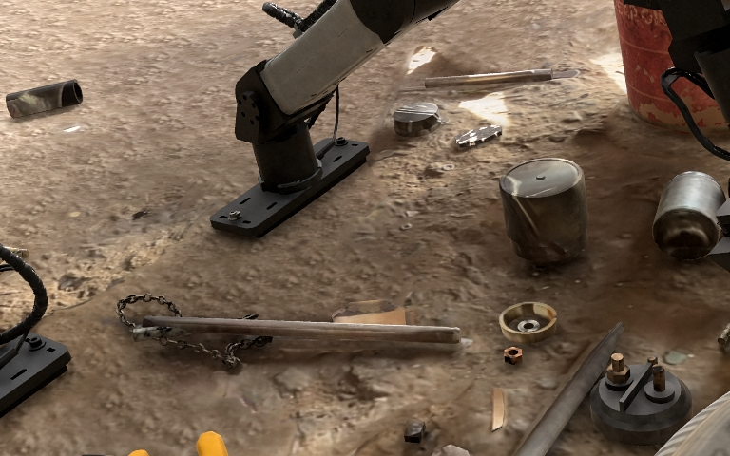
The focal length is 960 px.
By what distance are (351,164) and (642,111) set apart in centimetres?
31.7

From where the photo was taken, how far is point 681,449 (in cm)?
43.3

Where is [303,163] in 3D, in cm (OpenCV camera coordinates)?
(-6.4, -6.7, 100.6)

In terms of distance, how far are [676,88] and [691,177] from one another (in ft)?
0.620

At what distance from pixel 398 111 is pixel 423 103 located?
3.3cm

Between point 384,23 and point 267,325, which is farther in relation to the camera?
point 267,325

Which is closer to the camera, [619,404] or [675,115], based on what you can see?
[619,404]

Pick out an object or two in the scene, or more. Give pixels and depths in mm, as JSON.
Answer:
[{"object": "metal rod", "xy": [256, 328], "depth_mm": 790}, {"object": "dark grey round cap", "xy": [651, 410], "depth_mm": 607}, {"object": "dark metal chain", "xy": [232, 360], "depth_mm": 776}, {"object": "dark hollow sleeve", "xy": [48, 93], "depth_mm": 1474}, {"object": "long metal bar", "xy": [592, 369], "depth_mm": 665}, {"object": "dark grey metal cylinder", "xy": [547, 234], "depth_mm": 797}]

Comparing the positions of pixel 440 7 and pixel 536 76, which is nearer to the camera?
pixel 440 7

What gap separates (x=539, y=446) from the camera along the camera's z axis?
611 mm

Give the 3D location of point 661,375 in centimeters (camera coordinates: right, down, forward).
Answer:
(18.8, 9.4, 60.7)

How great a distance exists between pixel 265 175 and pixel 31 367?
32.5 centimetres

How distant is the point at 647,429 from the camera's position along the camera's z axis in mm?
604

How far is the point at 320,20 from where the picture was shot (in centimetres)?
83.6

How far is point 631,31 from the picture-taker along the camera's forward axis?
0.970m

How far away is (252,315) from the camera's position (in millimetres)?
824

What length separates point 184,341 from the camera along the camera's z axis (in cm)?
80.3

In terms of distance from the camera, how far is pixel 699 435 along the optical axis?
43.5 centimetres
